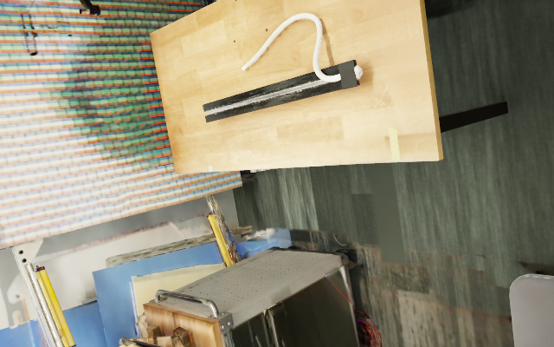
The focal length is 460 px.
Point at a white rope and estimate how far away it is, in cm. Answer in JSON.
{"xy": [282, 28], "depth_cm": 139.7}
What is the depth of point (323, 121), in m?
1.37
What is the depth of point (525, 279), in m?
1.25
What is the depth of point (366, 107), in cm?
125.9
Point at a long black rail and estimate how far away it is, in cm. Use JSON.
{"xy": [348, 77], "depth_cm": 121.5}
